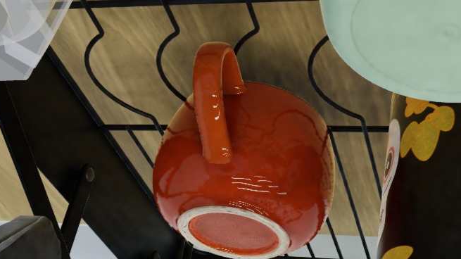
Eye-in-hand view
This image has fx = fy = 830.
Taken left-right from the claw, the black wire dish rack seen at column 115, row 198 is located 10.6 cm to the left.
Counting only the direction the gripper points, the black wire dish rack seen at column 115, row 198 is ahead of the jaw tips by 18.4 cm.
Of the surface at column 269, row 191 and the surface at column 181, row 233, the one the claw is nearest to is the surface at column 269, row 191.
With the gripper as reference, the orange mug seen at column 225, row 146 sits to the left.
The horizontal offset in the image from the tool tip to the surface at column 386, row 170 is 3.2 cm to the right.
